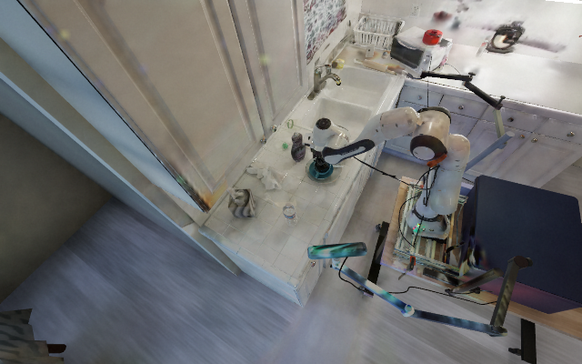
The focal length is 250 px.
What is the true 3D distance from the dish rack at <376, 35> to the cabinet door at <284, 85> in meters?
approximately 1.60 m
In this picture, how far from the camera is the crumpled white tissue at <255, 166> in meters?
approximately 1.59 m
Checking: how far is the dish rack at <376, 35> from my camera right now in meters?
approximately 2.14 m
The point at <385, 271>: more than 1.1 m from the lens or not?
yes
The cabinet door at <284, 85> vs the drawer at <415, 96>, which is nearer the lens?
the cabinet door
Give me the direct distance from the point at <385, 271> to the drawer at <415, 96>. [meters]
approximately 1.45 m
